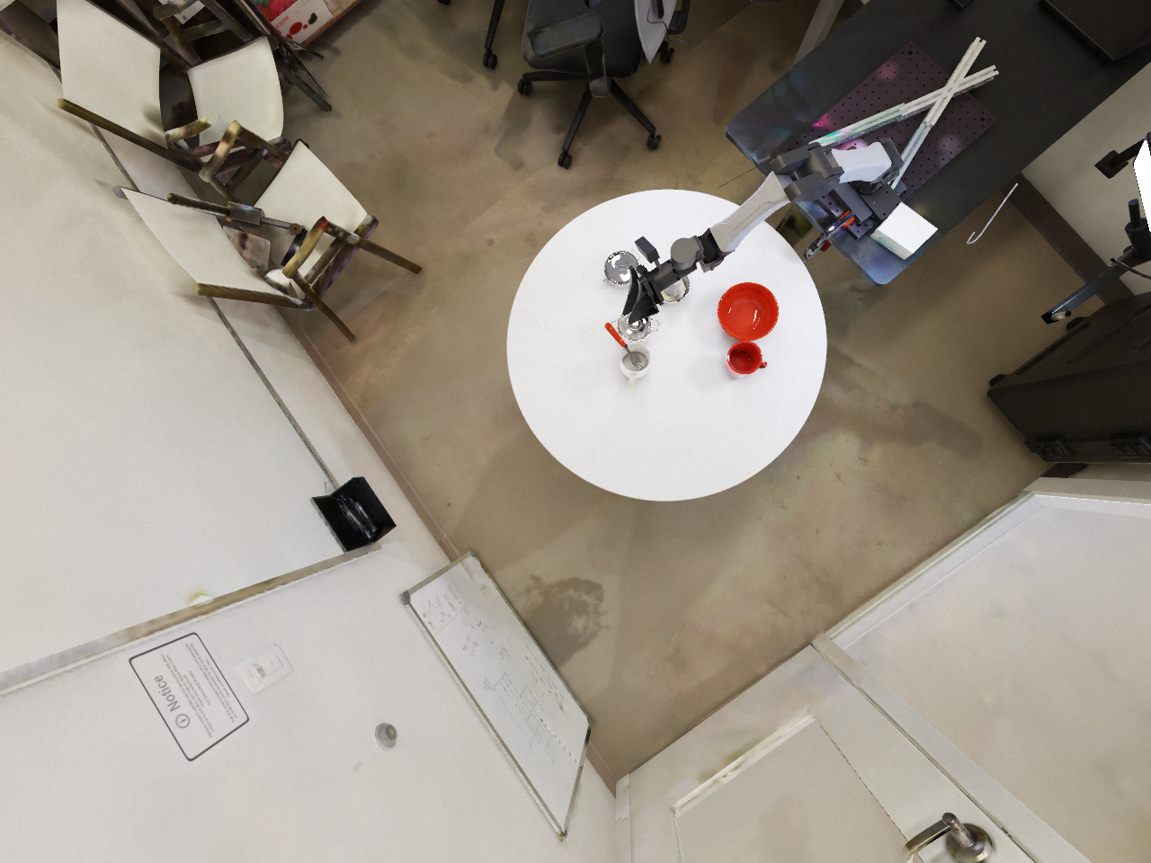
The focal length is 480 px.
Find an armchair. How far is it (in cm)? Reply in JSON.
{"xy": [202, 244], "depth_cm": 168.4}
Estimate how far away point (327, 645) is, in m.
1.167
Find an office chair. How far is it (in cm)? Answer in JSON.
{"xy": [590, 44], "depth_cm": 157.0}
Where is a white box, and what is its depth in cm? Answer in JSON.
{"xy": [900, 238], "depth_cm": 119.7}
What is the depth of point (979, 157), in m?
1.232
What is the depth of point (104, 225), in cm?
148.0
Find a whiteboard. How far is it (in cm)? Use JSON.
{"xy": [541, 744], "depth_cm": 166.2}
